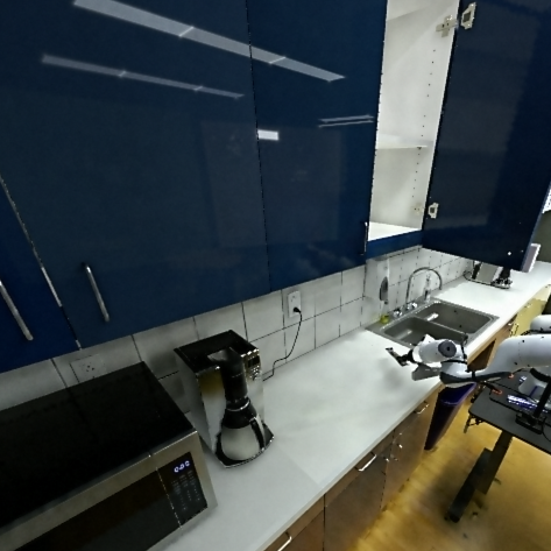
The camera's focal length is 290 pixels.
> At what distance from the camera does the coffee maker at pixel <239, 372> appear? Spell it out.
Eighty-seven centimetres.
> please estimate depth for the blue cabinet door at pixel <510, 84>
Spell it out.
Ninety-six centimetres.
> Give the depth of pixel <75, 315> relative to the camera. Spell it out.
Sixty centimetres.
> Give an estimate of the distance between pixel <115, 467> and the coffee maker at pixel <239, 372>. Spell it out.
Thirty-seven centimetres.
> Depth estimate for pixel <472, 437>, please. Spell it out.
One hundred seventy-four centimetres.
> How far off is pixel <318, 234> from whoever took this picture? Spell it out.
Ninety-one centimetres.
